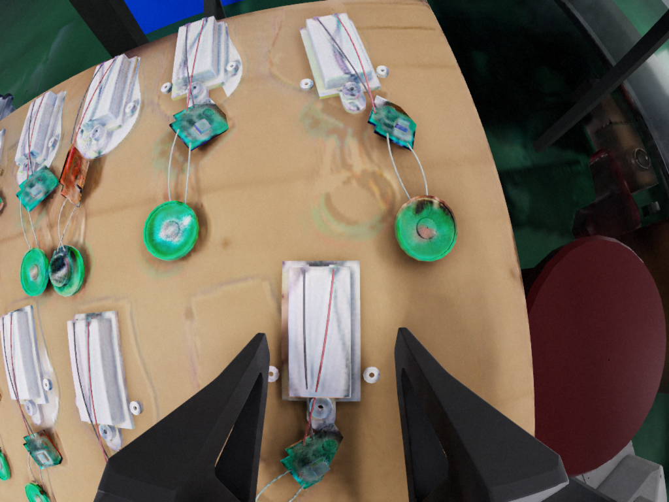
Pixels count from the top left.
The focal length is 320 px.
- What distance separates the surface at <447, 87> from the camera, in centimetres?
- 16.3 cm
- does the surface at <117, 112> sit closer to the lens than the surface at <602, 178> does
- Yes
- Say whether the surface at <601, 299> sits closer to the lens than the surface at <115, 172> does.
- No
